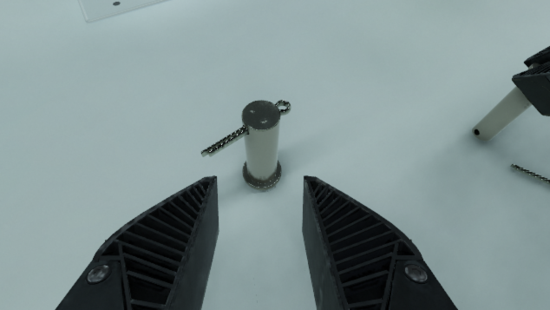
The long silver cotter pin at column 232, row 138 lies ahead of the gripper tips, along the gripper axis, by 27mm.
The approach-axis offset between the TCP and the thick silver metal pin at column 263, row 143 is 33mm.
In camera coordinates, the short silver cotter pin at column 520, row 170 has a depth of 188mm.
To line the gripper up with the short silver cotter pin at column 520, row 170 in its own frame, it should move 175mm right and 24mm down.
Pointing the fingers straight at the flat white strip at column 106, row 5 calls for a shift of 176mm left and 93mm up.
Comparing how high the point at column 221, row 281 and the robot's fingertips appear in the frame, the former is lower.
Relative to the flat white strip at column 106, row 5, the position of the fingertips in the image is lower.
